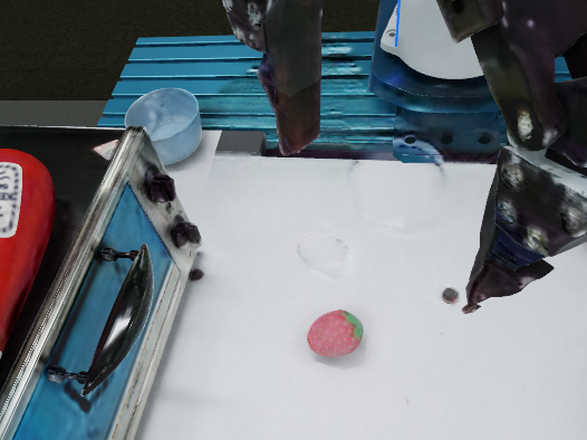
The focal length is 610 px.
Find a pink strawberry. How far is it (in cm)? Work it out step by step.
Position in the image: (344, 330)
Endpoints: (307, 333), (362, 333)
Span in pixels = 362 − 307 = 55 px
Actual span ≈ 5.9 cm
Distance = focal length × actual span ÷ span in pixels = 610 × 5.9 ÷ 55 = 65.4 cm
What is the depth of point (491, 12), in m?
0.117
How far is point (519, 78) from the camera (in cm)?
12.2
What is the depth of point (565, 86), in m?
0.120
